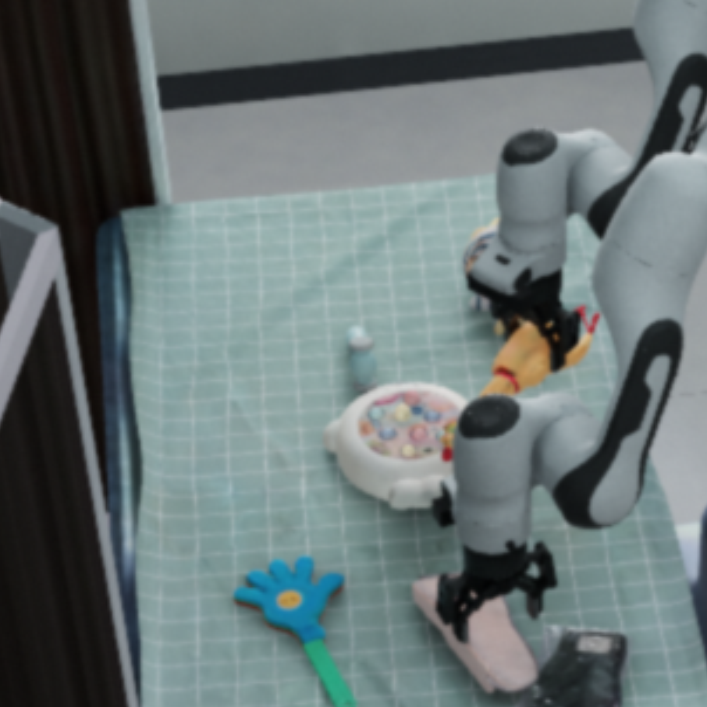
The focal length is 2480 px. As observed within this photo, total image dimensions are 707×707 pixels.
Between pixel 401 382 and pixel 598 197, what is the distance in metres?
0.47

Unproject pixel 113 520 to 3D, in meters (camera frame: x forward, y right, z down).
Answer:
(3.254, -0.312, 0.218)

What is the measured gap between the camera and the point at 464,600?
2.92 meters

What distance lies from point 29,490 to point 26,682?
0.16 m

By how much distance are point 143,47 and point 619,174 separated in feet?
2.92

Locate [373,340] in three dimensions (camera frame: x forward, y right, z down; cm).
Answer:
(340.0, 2.7, -1.8)

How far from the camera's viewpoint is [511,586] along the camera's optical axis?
9.573 feet

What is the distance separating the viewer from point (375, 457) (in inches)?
127.80

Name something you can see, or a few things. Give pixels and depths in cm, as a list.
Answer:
- blue hand clapper [277, 588]: 311.1 cm

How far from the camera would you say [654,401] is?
2706 millimetres

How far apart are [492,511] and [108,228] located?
1160 mm

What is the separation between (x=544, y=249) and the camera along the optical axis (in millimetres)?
3113

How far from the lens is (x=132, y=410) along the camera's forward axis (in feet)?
11.26

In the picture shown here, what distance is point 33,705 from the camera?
202.9 centimetres

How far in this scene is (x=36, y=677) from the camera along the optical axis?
6.693 ft
